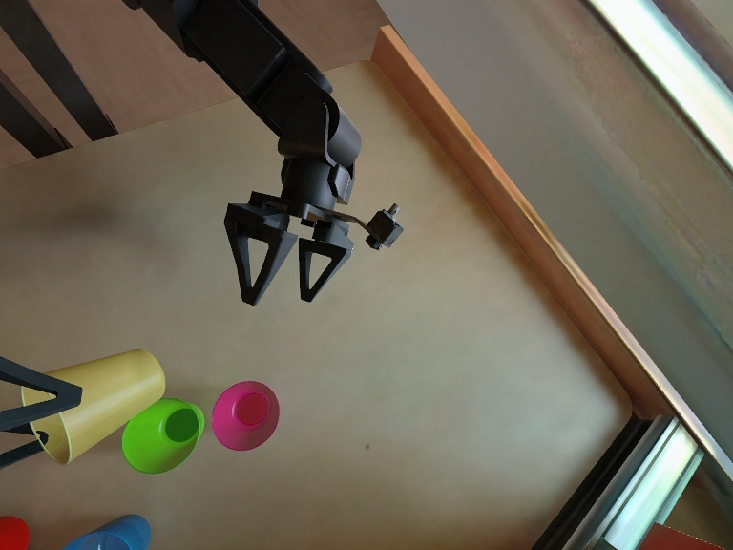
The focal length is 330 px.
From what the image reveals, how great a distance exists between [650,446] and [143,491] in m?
0.780

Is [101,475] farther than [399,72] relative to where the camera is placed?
No

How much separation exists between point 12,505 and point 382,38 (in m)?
0.941

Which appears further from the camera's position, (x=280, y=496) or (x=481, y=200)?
(x=481, y=200)

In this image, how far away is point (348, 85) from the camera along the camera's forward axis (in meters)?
0.692

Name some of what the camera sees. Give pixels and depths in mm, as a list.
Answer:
- yellow plastic cup (132, 391): 290 mm
- pink plastic cup (235, 418): 457 mm
- green plastic cup (179, 431): 438 mm

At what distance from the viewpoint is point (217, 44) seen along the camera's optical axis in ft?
1.097

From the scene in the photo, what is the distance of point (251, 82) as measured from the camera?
332 mm

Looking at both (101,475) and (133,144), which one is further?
(133,144)

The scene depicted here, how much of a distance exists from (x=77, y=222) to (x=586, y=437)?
35.80 inches

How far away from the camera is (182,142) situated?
56.2cm

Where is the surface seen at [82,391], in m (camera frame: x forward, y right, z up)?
(0.258, -0.225, -0.093)

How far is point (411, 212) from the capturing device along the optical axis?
0.635 meters

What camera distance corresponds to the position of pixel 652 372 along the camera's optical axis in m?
0.583

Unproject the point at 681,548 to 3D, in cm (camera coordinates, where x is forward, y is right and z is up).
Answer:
(43.5, 42.2, -36.5)

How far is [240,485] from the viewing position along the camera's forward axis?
438 millimetres

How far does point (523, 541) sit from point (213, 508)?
463 mm

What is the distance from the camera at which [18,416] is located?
0.726ft
